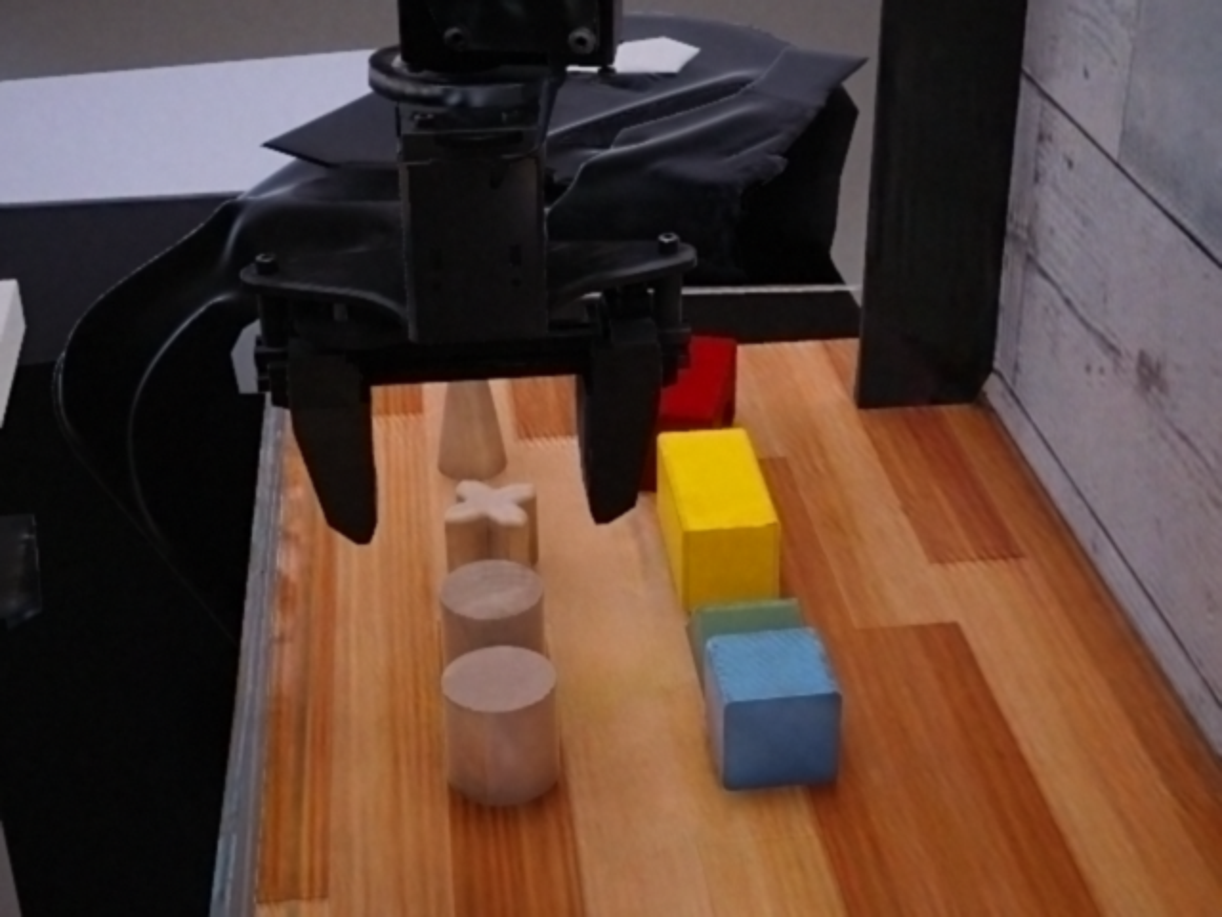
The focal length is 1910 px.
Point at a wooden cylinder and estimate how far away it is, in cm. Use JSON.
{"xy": [499, 770], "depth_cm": 48.1}
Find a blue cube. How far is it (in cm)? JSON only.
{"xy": [797, 698], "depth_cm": 47.9}
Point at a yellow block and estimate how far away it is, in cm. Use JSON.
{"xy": [701, 516], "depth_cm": 55.6}
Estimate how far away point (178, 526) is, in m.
0.850
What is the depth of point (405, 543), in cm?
60.1
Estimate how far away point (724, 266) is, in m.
0.821
